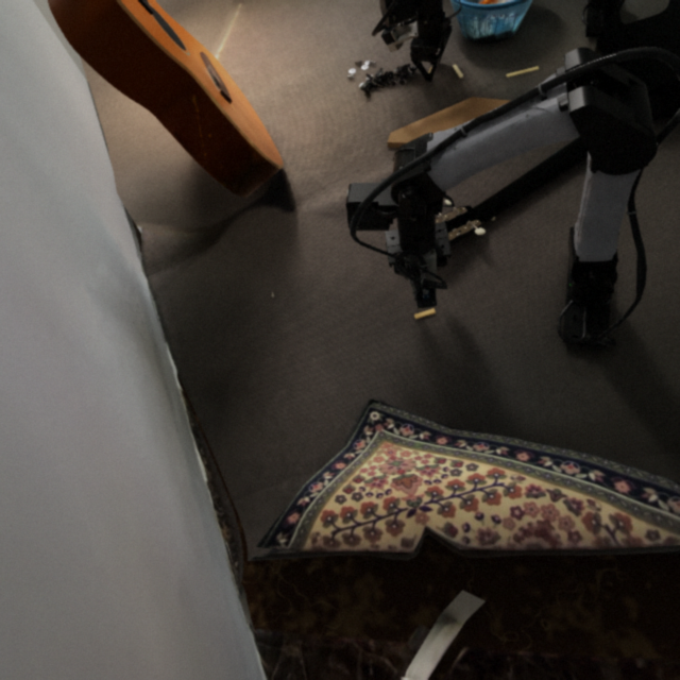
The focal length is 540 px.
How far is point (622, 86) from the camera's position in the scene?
24.02 inches

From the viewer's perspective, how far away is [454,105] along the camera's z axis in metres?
1.202

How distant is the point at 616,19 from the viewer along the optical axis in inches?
46.91

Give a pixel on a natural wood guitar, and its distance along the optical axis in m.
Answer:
[146, 75], 0.855 m

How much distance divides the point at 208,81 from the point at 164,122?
0.124 metres

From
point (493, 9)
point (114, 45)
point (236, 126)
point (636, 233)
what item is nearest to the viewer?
point (636, 233)

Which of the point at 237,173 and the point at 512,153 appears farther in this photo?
the point at 237,173

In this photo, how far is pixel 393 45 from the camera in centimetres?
124.1

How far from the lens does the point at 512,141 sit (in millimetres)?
633

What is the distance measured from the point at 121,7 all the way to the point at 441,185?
0.530m

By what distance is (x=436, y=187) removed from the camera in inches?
27.63

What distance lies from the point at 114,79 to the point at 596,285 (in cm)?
81.3

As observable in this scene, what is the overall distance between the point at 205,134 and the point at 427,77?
59.2 centimetres

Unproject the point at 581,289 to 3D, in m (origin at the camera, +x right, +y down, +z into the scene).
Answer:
(0.402, -0.084, 0.893)

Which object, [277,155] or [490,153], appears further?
[277,155]

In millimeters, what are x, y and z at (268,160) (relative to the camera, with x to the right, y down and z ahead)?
(-139, -347, 1042)

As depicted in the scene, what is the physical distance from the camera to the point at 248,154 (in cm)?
100.5

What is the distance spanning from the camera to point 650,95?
103.0cm
